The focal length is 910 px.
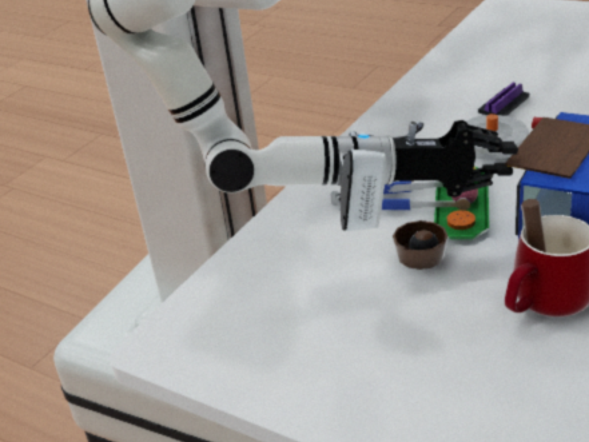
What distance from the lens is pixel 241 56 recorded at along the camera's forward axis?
1.547 meters

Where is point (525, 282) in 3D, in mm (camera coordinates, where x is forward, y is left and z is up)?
(1021, -256, -68)

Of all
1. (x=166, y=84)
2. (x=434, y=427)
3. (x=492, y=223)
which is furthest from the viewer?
(x=492, y=223)

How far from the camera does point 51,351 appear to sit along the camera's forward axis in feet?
7.299

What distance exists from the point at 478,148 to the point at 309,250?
31.0 centimetres

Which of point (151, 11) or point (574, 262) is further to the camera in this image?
point (574, 262)

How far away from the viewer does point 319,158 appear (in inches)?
40.65

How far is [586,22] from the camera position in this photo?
169.2 centimetres

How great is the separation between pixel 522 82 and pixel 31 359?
1358 millimetres

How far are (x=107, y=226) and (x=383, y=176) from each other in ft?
6.014

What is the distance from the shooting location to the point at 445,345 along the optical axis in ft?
3.329

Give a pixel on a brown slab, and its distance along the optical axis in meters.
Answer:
(546, 146), 1.112 meters

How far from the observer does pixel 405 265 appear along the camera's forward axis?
1139mm

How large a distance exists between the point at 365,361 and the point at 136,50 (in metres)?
0.421

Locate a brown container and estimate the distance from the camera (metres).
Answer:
(426,257), 1.117 metres

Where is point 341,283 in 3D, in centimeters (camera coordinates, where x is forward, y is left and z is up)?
(112.6, -5.8, -7.8)

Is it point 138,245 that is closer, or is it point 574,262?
point 574,262

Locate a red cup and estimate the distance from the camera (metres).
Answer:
(572, 259), 0.985 metres

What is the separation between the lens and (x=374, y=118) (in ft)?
4.844

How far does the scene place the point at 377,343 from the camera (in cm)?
102.8
